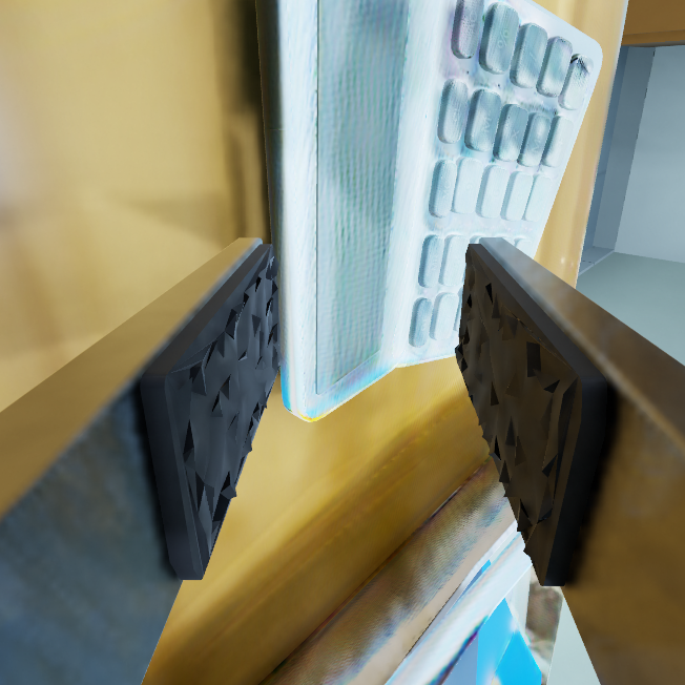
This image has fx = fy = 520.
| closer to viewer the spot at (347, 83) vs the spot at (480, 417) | The spot at (480, 417) |
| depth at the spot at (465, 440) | 27 centimeters |
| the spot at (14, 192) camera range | 9 centimeters |
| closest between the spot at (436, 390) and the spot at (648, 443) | The spot at (648, 443) |
